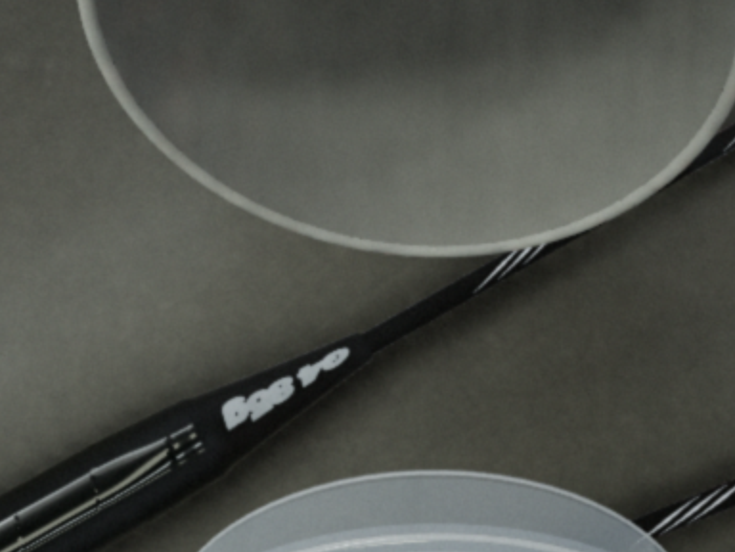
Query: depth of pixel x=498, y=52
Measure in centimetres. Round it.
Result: 15
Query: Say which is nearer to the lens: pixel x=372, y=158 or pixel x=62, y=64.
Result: pixel x=372, y=158
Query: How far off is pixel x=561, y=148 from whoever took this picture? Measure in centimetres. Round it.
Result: 14
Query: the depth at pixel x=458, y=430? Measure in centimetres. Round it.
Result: 33
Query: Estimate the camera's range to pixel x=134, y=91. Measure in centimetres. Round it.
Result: 12
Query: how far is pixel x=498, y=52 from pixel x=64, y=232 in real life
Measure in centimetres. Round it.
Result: 23
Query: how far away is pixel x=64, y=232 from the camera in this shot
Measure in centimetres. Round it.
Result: 35
